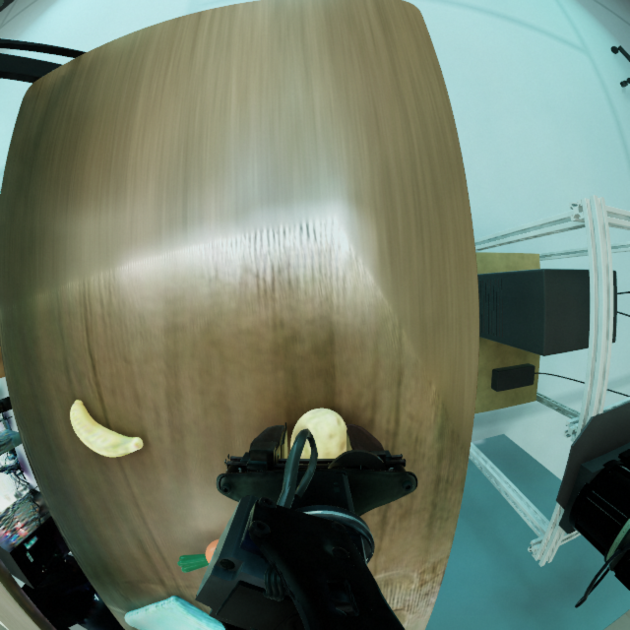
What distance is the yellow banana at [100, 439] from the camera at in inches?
7.5 inches
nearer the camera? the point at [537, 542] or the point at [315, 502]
The point at [315, 502]
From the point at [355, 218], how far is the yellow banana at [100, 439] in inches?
10.0 inches
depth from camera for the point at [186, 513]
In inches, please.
8.5 inches
